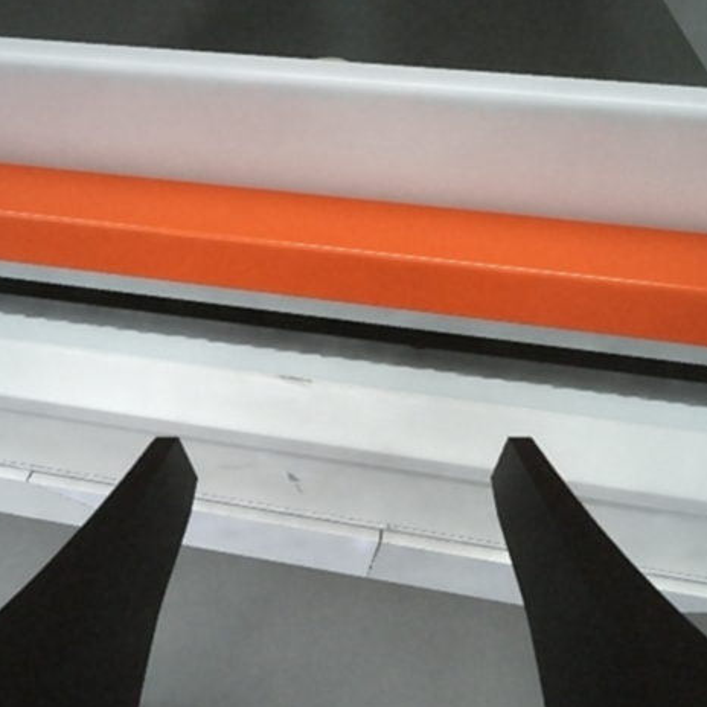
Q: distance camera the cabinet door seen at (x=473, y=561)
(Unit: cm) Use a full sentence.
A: From where the picture was taken, the cabinet door seen at (x=473, y=561) is about 41.1 centimeters away.
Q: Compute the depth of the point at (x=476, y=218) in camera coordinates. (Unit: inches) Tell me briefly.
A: The point at (x=476, y=218) sits 5.1 inches from the camera.
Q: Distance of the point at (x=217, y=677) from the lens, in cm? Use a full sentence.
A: The z-distance from the camera to the point at (x=217, y=677) is 81.7 centimeters.
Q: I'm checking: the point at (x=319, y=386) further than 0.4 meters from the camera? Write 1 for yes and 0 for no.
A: 0
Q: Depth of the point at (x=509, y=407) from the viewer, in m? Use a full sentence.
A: The point at (x=509, y=407) appears at a camera distance of 0.191 meters.
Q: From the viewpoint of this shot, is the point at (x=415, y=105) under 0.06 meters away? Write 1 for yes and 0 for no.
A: 0
